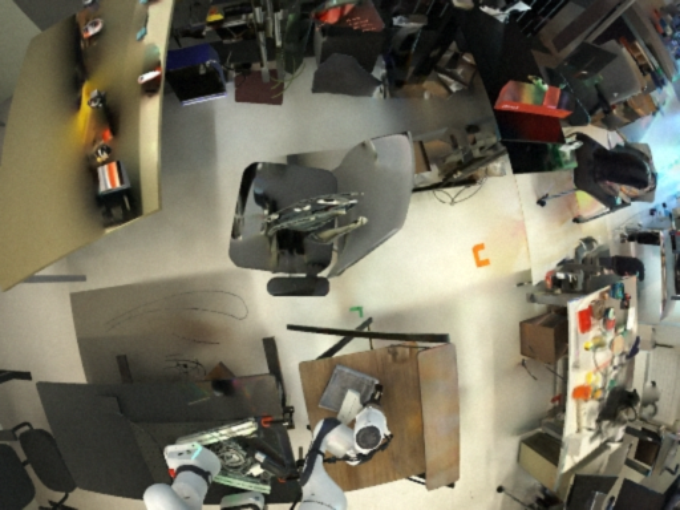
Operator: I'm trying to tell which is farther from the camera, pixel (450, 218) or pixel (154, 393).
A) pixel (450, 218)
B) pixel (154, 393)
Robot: A) pixel (450, 218)
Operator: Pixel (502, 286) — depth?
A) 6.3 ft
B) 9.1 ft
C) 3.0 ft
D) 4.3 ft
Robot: A) 6.3 ft
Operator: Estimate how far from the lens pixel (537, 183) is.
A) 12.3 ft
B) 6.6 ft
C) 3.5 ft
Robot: B) 6.6 ft
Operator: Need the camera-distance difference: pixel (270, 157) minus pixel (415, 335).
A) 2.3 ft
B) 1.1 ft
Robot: A) 2.3 ft
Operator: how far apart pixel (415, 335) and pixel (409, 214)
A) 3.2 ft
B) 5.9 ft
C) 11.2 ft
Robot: A) 3.2 ft
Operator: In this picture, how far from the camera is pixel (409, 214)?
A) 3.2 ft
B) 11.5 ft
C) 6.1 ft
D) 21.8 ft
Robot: C) 6.1 ft
